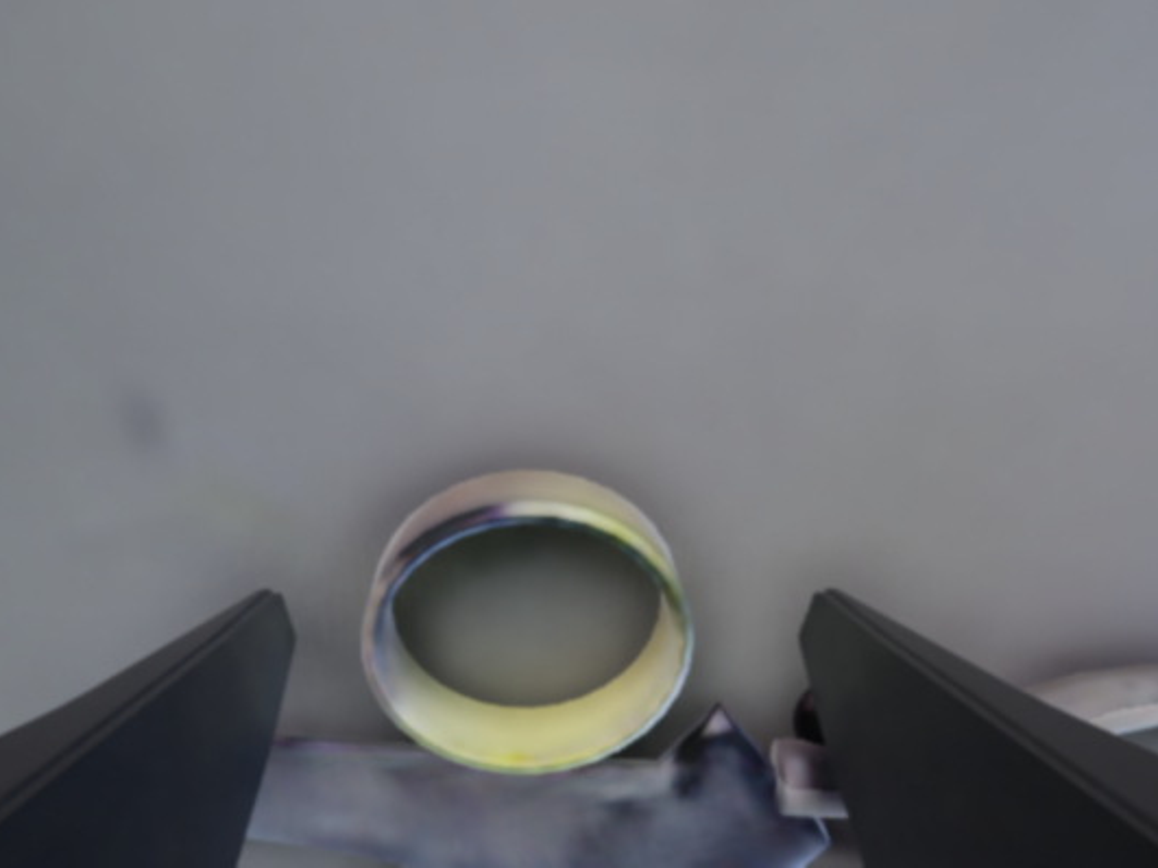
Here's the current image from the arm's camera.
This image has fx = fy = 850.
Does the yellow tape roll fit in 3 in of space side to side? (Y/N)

Y

